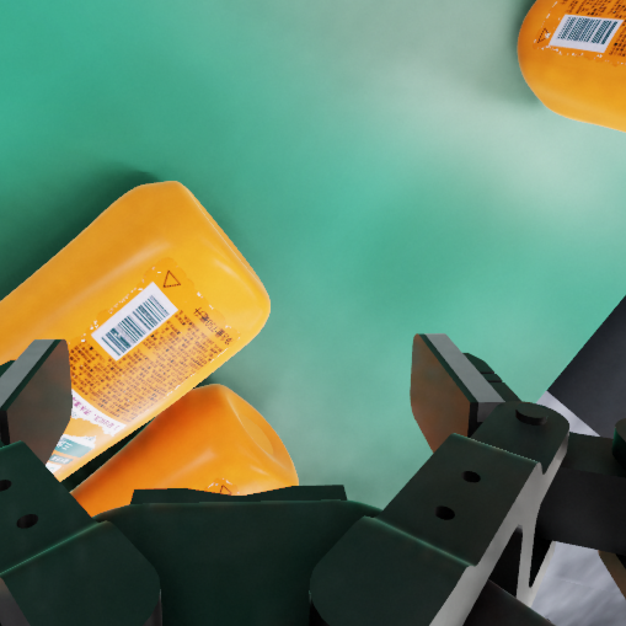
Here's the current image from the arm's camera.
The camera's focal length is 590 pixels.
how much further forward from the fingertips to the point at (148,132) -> approximately 13.8 centimetres
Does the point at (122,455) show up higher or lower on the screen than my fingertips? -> lower
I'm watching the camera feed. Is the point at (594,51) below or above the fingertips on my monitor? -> above
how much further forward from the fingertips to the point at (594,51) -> approximately 14.1 centimetres
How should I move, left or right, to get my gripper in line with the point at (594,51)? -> right
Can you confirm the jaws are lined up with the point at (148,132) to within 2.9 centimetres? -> nope
